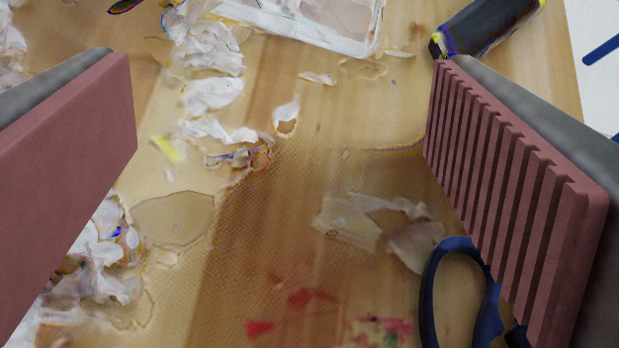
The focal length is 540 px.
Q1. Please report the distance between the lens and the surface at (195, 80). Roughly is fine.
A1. 27cm.

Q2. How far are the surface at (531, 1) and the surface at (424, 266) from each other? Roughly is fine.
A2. 20cm.

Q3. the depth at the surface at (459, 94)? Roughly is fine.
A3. 9cm.

